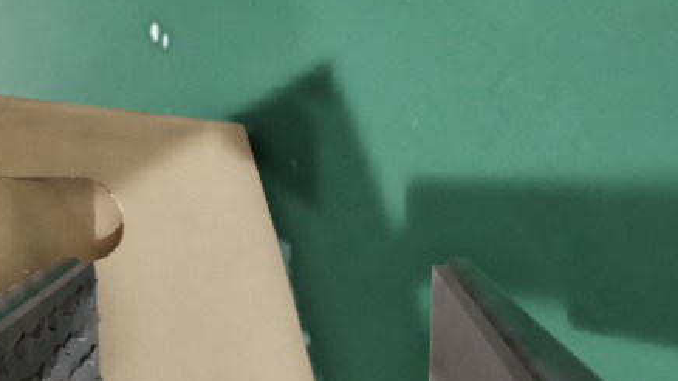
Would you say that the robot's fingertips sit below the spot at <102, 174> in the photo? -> Yes.
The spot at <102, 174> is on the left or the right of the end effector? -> Left.
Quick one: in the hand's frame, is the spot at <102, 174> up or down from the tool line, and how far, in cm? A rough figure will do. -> 2 cm up.
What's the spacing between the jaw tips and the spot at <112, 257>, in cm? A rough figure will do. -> Roughly 4 cm.
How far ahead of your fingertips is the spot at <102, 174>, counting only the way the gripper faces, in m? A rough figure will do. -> Roughly 0.03 m.
